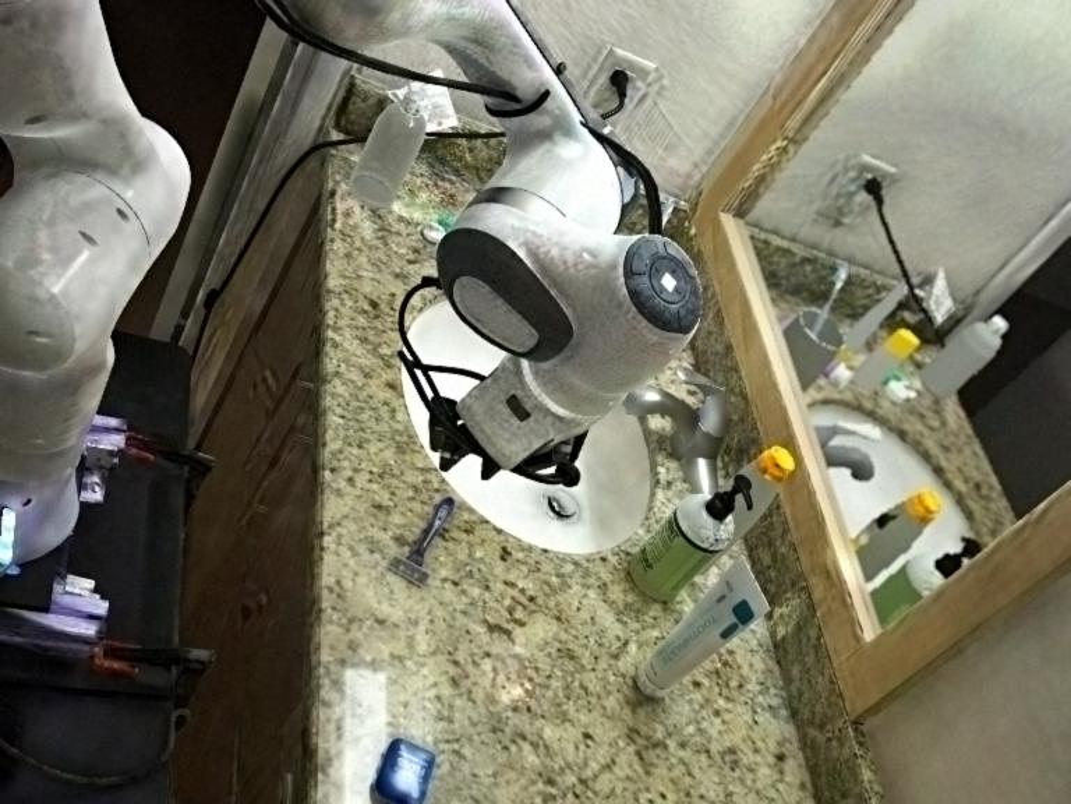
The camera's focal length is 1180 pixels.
The estimated width of the clear bottle near (386, 145) is 0.2 feet.
The width across the green soap bottle near (670, 554) works out to 0.2 feet.
Of the tap near (702, 437) and the green soap bottle near (670, 554), the lower depth value goes to the green soap bottle.
When the clear bottle near (386, 145) and the white tube near (697, 626) are compared by distance to the camera, the closer is the white tube.
